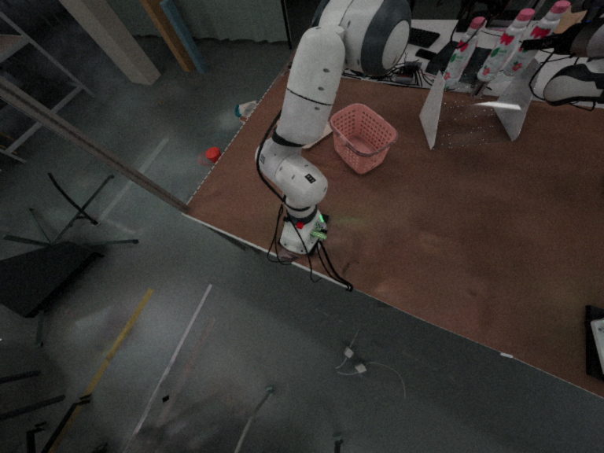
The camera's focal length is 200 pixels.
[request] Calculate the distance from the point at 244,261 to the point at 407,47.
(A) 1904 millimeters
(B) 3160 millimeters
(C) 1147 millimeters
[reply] (A)
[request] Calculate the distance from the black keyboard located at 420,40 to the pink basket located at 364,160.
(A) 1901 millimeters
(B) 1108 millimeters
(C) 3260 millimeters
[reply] (B)
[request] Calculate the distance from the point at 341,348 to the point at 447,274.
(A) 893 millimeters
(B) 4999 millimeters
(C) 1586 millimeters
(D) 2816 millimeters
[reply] (A)
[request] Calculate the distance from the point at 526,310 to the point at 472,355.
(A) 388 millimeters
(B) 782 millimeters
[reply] (B)
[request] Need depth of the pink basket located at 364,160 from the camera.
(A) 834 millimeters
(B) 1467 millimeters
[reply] (A)
